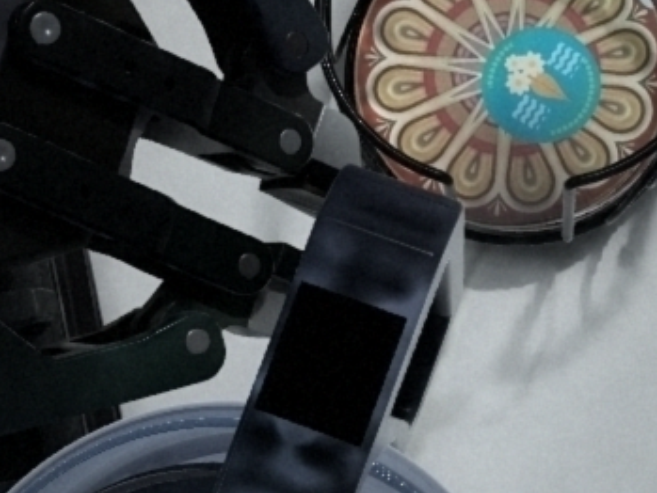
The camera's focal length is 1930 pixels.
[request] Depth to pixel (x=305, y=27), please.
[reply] 39.2 cm
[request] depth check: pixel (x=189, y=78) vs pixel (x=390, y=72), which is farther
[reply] Pixel (x=390, y=72)
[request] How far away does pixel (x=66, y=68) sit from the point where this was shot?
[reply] 36.5 cm
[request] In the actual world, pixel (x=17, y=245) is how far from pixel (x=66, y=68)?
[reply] 3.5 cm
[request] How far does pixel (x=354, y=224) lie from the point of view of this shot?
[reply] 36.3 cm
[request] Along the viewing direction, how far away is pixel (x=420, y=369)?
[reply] 43.6 cm
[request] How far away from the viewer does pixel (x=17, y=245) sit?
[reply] 36.7 cm
